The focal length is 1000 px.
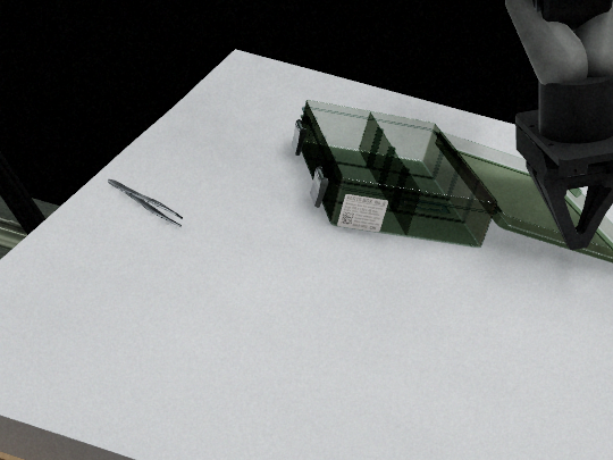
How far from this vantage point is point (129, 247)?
2.198 feet

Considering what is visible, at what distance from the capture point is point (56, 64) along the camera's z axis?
7.111 feet

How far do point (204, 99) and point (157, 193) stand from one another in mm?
268

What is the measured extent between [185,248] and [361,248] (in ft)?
0.48

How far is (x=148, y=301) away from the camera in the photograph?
0.61 m

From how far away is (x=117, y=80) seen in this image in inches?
85.20

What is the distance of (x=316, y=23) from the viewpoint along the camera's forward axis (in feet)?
6.66

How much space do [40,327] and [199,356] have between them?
0.09m

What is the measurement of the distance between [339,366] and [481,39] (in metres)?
1.51

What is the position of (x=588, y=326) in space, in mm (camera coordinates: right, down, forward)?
(200, 69, 731)

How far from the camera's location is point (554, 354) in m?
0.68

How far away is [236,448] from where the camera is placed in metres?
0.50

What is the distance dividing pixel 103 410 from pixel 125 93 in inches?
68.54

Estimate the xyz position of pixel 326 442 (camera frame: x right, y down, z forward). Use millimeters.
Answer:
(10, 110, 520)

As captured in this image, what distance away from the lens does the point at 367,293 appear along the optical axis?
0.69 metres

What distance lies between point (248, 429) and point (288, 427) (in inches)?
0.93

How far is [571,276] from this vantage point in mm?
809

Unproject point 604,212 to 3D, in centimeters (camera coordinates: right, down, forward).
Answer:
(23.0, -1.3, 79.7)
